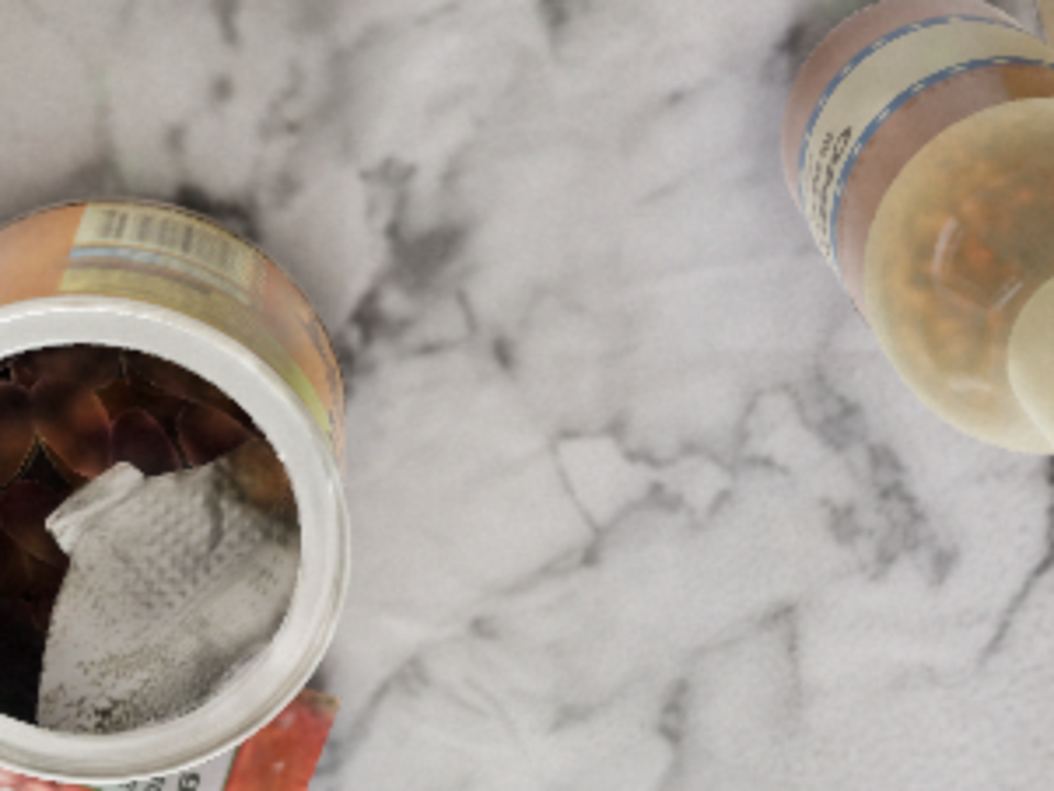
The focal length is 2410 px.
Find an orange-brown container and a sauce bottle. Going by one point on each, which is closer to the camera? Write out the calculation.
Orange-brown container: pixel (82, 372), depth ≈ 42.5 cm
Sauce bottle: pixel (975, 176), depth ≈ 32.5 cm
Compare the depths: 32.5 < 42.5
Closer: sauce bottle
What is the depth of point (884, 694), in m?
0.466
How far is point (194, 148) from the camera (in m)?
0.428
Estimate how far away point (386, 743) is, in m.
0.474
